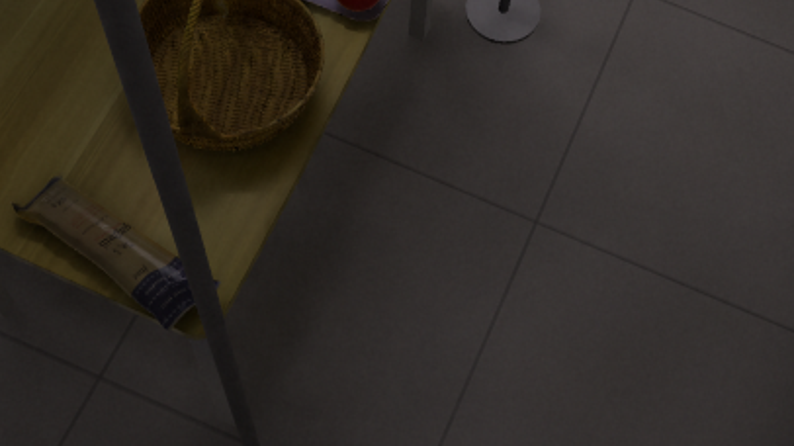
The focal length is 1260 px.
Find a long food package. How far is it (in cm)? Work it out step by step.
Location: (61, 212)
Edge pixels: (40, 191), (191, 307)
Apparent span = √((191 − 40)² + (307 − 191)²) = 190 px
Actual span ≈ 24.0 cm
Distance = focal length × actual span / apparent span = 1260 × 24.0 / 190 = 159.2 cm
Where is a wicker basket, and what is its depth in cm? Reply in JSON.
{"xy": [270, 53], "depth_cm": 173.3}
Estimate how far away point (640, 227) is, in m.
2.495
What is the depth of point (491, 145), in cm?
254.2
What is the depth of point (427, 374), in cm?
230.5
